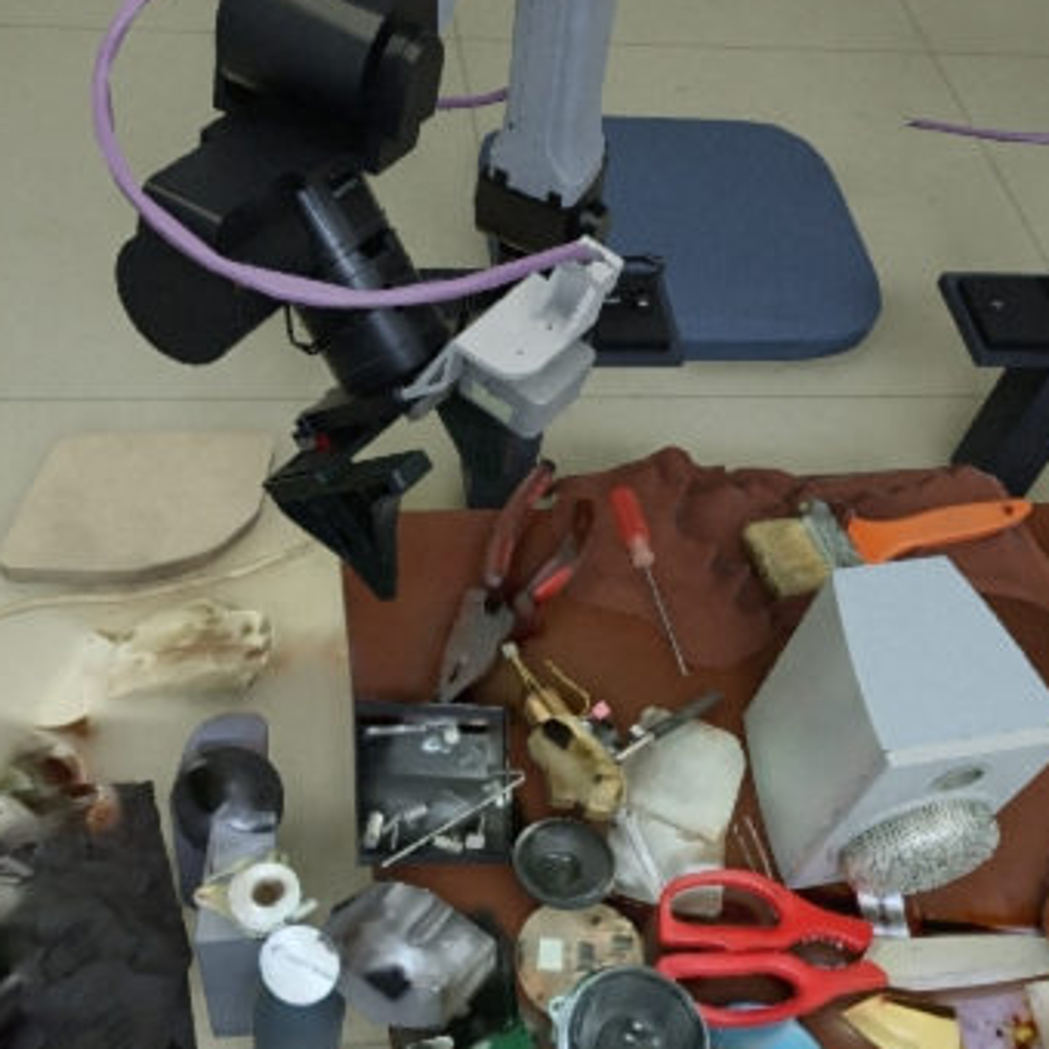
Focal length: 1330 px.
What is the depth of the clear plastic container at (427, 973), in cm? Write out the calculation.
True size ≈ 8.6 cm
Edge pixels: (336, 904), (462, 1005)
Apparent size = √((462 - 336)² + (1005 - 904)²) = 161 px
Depth = focal length × true size / apparent size = 1330 × 8.6 / 161 = 71.0 cm
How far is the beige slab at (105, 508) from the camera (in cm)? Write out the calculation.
True size ≈ 19.9 cm
Edge pixels: (18, 511), (261, 505)
Apparent size = √((261 - 18)² + (511 - 505)²) = 243 px
Depth = focal length × true size / apparent size = 1330 × 19.9 / 243 = 108.9 cm
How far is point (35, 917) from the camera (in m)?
0.865
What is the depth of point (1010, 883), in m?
0.772
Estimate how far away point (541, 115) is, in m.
0.803
